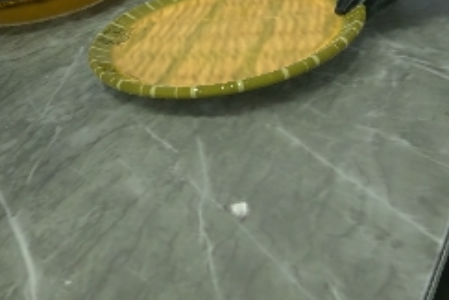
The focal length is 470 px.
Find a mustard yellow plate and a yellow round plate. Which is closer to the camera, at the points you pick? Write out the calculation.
Mustard yellow plate: pixel (41, 6), depth ≈ 38.6 cm
Yellow round plate: pixel (231, 32), depth ≈ 32.3 cm
Comparison: 32.3 < 38.6
Answer: yellow round plate
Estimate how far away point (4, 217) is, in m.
0.21
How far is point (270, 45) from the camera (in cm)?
29.6
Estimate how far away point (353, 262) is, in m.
0.17
